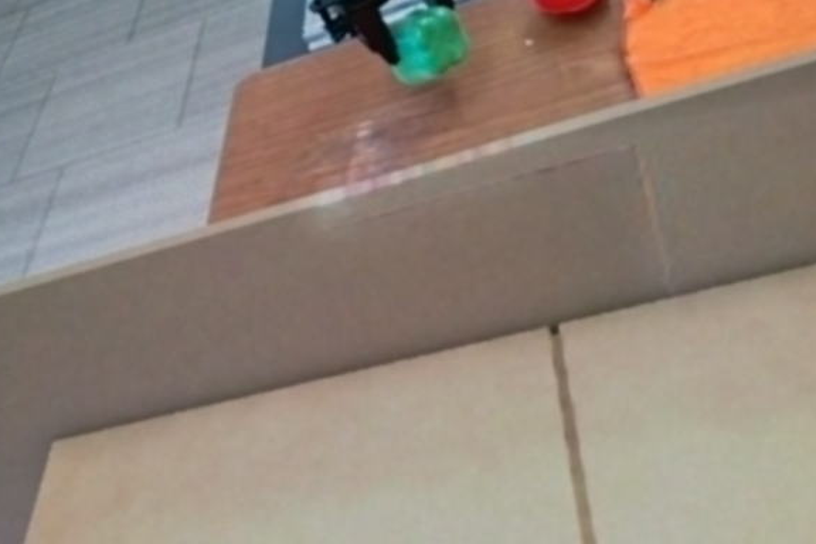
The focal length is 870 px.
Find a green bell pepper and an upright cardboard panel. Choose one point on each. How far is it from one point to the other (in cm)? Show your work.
Green bell pepper: at (422, 34), depth ≈ 53.2 cm
Upright cardboard panel: at (220, 318), depth ≈ 35.1 cm
Offset in the image plane ≈ 18.5 cm
Depth offset = 53.2 − 35.1 = 18.1 cm
Total distance = √(offset in the image plane² + depth offset²) = √(18.5² + 18.1²) = 25.9 cm
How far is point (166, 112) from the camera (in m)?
2.234
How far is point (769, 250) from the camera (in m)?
0.335
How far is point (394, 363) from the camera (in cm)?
38.6
